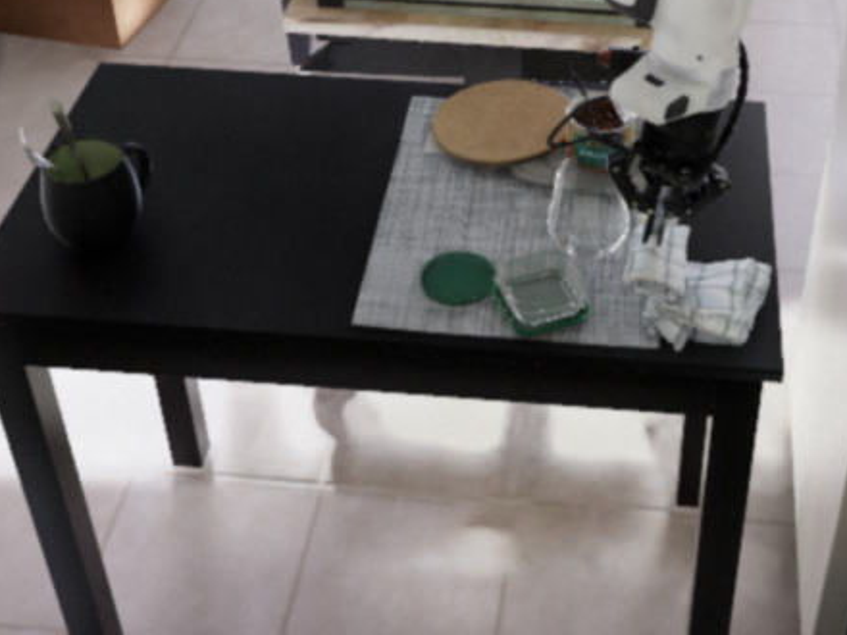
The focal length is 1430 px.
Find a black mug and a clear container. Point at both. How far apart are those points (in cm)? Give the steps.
Black mug: at (101, 208), depth ≈ 157.0 cm
Clear container: at (539, 283), depth ≈ 157.1 cm
Difference across the image ≈ 48.9 cm
Depth difference = 157.1 − 157.0 = 0.1 cm
Distance = √(difference across the image² + depth difference²) = √(48.9² + 0.1²) = 48.9 cm
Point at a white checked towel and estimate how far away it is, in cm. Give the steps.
Location: (674, 314)
Edges: (627, 265), (754, 320)
Size in the image = √((754 − 627)² + (320 − 265)²) = 138 px
True size ≈ 15.2 cm
Depth = focal length × true size / size in the image = 1430 × 15.2 / 138 = 157.5 cm
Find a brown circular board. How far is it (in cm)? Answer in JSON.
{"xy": [528, 108], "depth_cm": 182.4}
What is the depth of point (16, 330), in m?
1.581
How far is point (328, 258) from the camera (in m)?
1.619
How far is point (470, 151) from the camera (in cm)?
175.7
